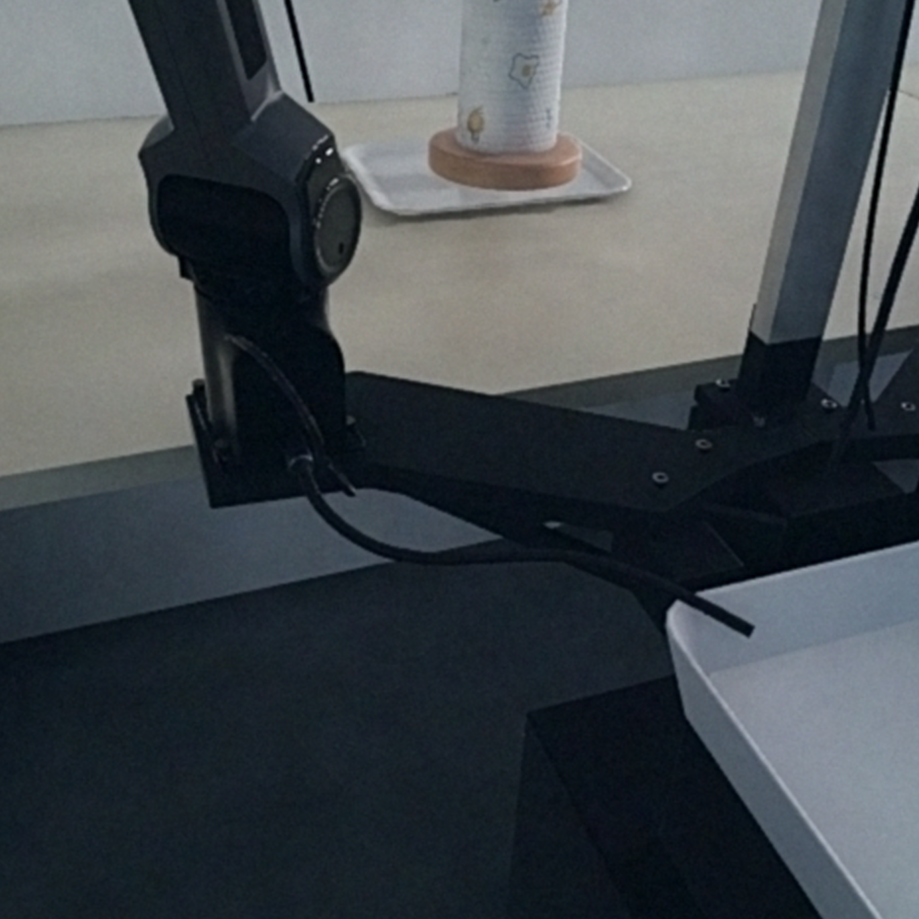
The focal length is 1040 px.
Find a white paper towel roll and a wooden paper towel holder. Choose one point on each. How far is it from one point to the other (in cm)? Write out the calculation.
White paper towel roll: pixel (509, 64), depth ≈ 80.3 cm
Wooden paper towel holder: pixel (549, 174), depth ≈ 83.2 cm
Gap in the image plane ≈ 8.5 cm
Depth gap = 83.2 − 80.3 = 2.9 cm
Distance = √(gap in the image plane² + depth gap²) = √(8.5² + 2.9²) = 9.0 cm
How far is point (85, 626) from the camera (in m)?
1.561
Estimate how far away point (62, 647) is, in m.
1.523
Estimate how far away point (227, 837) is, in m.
1.271
